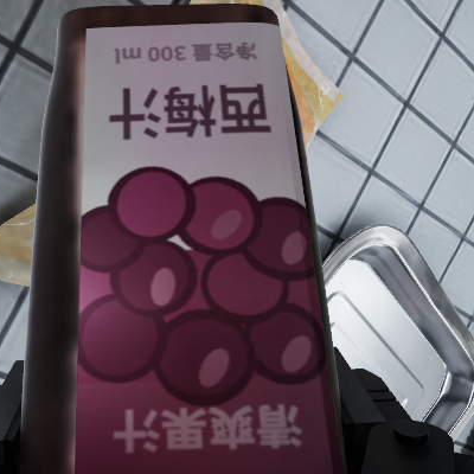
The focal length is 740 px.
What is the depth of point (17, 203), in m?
0.277
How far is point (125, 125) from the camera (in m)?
0.141
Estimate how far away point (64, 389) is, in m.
0.117
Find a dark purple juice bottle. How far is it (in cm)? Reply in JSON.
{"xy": [133, 204], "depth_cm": 13.3}
